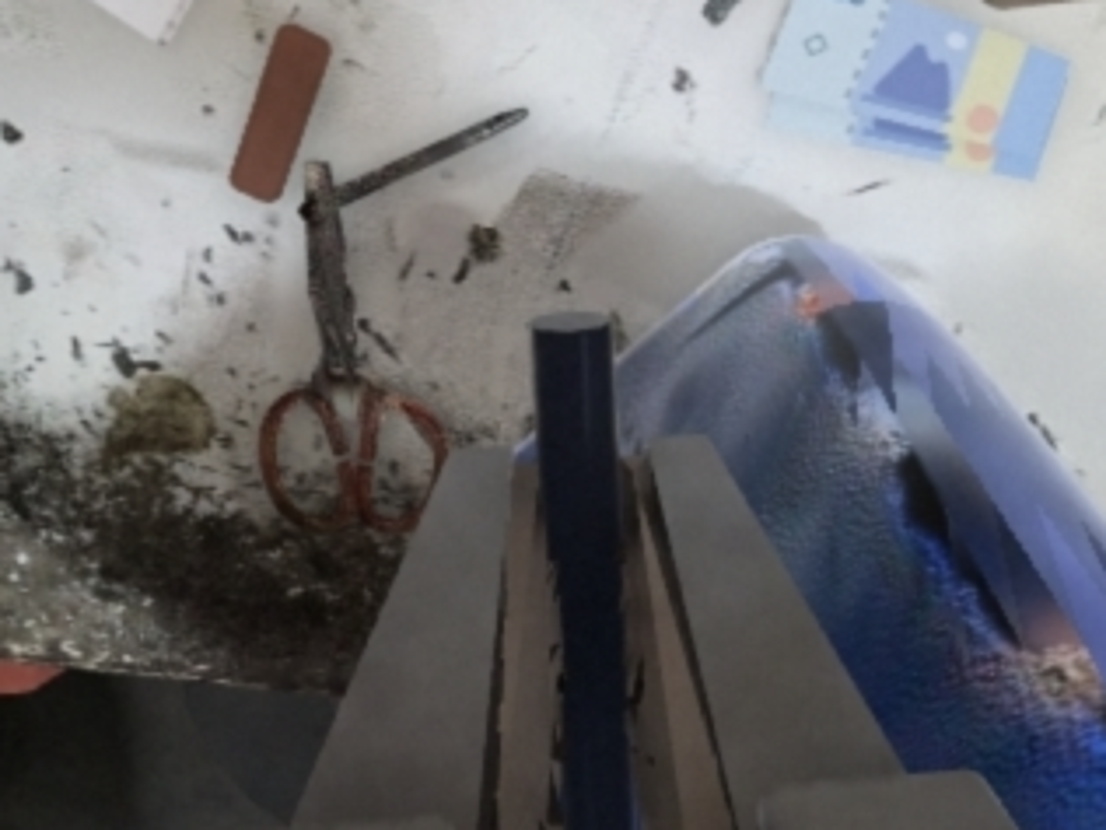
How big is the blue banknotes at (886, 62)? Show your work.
True size ≈ 13.3 cm
Endpoints: (784, 23), (1045, 123)
Apparent size = √((1045 - 784)² + (123 - 23)²) = 280 px
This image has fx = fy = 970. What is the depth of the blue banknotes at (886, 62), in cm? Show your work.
Distance = focal length × true size / apparent size = 970 × 13.3 / 280 = 46.1 cm
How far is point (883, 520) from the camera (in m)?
0.222
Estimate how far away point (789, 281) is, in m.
0.379
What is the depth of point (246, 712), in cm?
102.2
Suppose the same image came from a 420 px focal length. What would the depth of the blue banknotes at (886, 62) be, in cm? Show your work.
Distance = focal length × true size / apparent size = 420 × 13.3 / 280 = 19.9 cm
